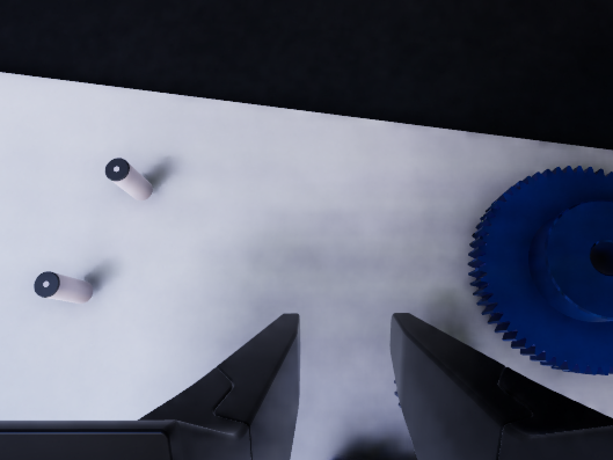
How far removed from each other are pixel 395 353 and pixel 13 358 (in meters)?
0.123

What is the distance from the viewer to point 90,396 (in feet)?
0.442

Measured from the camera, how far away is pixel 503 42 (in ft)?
0.552

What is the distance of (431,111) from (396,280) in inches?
2.60

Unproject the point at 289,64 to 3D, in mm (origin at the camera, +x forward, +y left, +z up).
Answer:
(170, 7, 64)

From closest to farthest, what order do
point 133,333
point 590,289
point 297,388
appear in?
point 297,388 < point 590,289 < point 133,333

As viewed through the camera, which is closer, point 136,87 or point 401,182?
point 401,182

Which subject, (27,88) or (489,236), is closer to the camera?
(489,236)

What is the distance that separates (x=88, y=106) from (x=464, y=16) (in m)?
0.146

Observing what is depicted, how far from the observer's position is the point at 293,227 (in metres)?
0.146

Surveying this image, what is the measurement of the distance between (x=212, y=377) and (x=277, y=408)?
1.2 cm

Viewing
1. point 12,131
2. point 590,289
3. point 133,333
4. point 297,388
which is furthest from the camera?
point 12,131

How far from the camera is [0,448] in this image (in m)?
0.032

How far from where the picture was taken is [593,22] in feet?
0.553

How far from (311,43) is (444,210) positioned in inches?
3.30

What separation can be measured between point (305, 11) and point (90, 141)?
0.097 metres

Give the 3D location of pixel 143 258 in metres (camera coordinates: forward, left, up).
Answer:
(0.146, 0.055, -0.010)

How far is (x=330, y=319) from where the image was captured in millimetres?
137

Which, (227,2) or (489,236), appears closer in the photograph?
(489,236)

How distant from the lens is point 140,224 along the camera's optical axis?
149 millimetres

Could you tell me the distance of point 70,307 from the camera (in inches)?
5.61

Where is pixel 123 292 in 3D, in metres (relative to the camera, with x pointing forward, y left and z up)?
(0.143, 0.061, -0.021)

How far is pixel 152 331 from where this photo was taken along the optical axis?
5.47 inches
